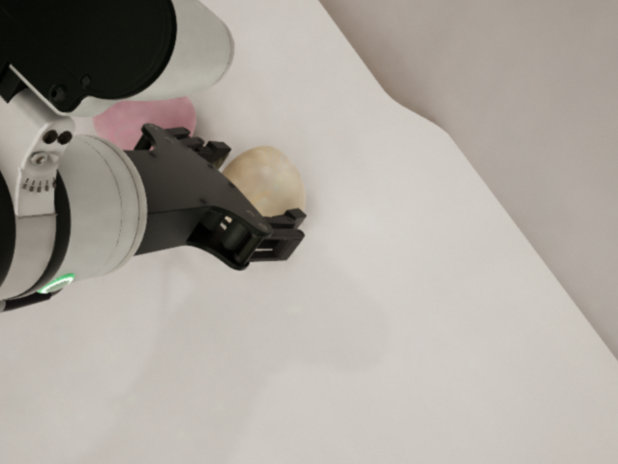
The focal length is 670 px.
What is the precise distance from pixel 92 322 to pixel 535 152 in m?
0.288

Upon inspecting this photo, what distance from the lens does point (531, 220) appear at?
450 millimetres

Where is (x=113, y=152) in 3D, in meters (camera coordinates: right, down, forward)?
(-0.075, -0.030, 0.257)

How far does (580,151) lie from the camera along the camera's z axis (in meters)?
0.390

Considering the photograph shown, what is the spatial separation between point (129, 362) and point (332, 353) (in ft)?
0.385

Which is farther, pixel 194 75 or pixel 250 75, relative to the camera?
pixel 250 75

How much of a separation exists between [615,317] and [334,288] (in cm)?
17.4

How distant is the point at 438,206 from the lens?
0.463 metres

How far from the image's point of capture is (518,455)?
38.7cm

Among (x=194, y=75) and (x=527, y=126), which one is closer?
(x=194, y=75)

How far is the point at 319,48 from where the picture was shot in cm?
51.8

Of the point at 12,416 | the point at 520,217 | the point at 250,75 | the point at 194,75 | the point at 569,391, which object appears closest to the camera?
the point at 194,75

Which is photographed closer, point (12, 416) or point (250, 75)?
point (12, 416)

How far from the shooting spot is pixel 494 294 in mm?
436

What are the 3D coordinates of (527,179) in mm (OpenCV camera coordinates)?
(142, -34, 439)

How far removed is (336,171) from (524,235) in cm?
13.6

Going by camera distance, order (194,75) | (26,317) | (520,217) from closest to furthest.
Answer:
(194,75) → (26,317) → (520,217)

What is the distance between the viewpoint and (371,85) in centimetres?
50.8

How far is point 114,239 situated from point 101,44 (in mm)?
87

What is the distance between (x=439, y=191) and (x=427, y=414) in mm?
157

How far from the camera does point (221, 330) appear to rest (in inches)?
15.62

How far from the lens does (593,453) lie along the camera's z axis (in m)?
0.395

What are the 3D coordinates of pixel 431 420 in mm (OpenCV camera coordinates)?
(71, 110, 390)
